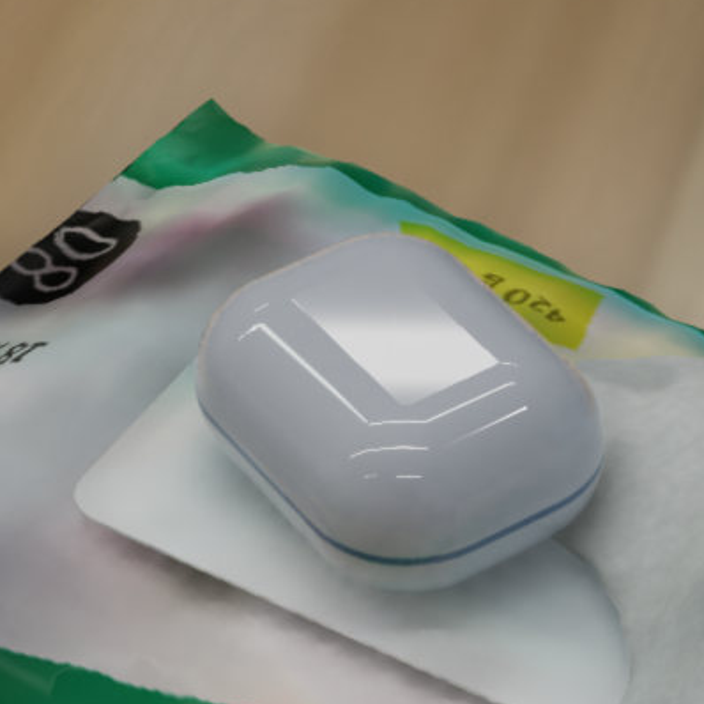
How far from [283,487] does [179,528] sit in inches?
1.10

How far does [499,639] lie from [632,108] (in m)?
0.202

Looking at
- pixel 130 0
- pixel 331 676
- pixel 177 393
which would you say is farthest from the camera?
pixel 130 0

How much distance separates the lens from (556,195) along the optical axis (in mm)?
692

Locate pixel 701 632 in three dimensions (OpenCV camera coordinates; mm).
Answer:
(50, 40, 513)

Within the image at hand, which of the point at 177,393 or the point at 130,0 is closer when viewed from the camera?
the point at 177,393

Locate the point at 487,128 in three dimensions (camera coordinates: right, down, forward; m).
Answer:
(0.027, -0.044, 0.709)

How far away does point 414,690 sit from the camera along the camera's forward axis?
535 millimetres

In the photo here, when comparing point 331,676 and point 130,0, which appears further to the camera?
point 130,0

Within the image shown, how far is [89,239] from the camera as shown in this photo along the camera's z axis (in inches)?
25.49

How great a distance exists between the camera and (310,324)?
0.540 metres

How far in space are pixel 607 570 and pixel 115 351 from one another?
4.03 inches

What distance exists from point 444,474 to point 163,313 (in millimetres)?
96

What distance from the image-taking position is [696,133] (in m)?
0.705

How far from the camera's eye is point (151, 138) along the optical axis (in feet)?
2.332

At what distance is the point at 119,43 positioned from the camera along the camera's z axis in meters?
0.735

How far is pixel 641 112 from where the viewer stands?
71.1 centimetres

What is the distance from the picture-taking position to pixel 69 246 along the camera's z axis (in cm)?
64.5

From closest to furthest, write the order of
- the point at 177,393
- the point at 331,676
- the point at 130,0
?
the point at 331,676 → the point at 177,393 → the point at 130,0

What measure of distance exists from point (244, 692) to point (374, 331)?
0.057 meters

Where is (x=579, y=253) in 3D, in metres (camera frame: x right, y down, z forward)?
(0.043, -0.018, 0.679)

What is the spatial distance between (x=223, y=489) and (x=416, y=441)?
0.165 ft
